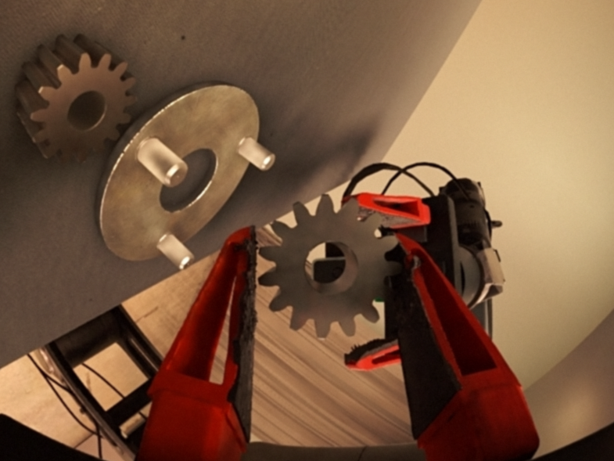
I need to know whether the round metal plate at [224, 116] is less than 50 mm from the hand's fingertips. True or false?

false

